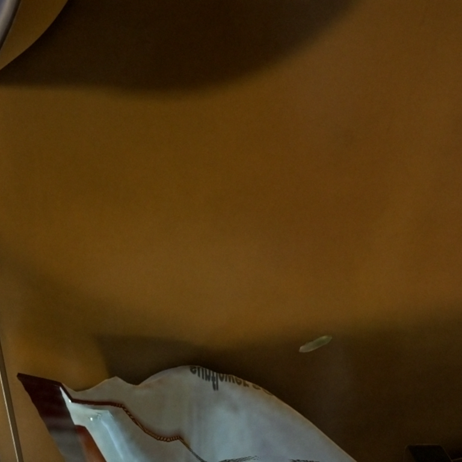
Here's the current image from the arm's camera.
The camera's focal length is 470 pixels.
How far is the surface at (9, 455) displaced vertically from the end effector's aim, in the end effector frame? [cm] Down 1.0cm.
Left/right offset of the surface at (9, 455) with respect to the end effector? [cm] Left 5.1cm.
How much reach is still needed along the approach axis to get level with the surface at (9, 455)? [cm] About 0.5cm.
